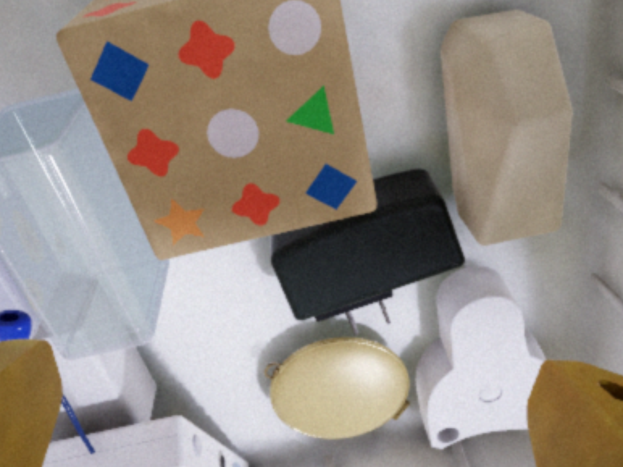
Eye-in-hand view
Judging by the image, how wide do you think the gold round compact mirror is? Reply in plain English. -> The gold round compact mirror measures 5.6 cm across.
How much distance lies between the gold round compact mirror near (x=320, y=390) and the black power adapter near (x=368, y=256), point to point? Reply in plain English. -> The vector from the gold round compact mirror near (x=320, y=390) to the black power adapter near (x=368, y=256) has a length of 6.7 cm.
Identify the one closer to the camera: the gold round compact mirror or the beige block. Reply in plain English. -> Between the beige block and the gold round compact mirror, the nearer to the camera turns out to be the beige block.
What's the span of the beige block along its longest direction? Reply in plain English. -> The longest side of the beige block is approximately 6.4 cm.
